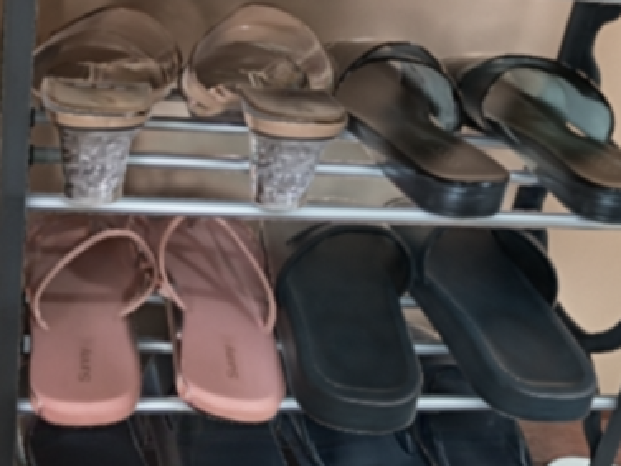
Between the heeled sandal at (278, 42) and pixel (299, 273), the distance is 19 cm.
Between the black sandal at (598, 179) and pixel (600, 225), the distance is 3 cm.
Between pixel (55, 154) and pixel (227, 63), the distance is 16 cm.
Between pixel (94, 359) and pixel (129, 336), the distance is 3 cm.
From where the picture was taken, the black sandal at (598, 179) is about 57 cm away.
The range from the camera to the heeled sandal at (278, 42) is 59 cm.
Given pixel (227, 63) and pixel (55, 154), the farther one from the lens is pixel (227, 63).
